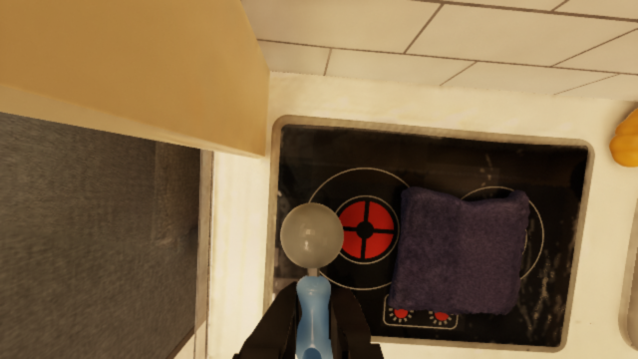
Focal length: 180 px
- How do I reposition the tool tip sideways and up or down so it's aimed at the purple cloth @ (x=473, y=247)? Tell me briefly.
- Shift it 12.4 cm to the right and 0.9 cm up.
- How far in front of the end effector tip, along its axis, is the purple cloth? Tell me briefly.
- 4.1 cm in the pointing direction.
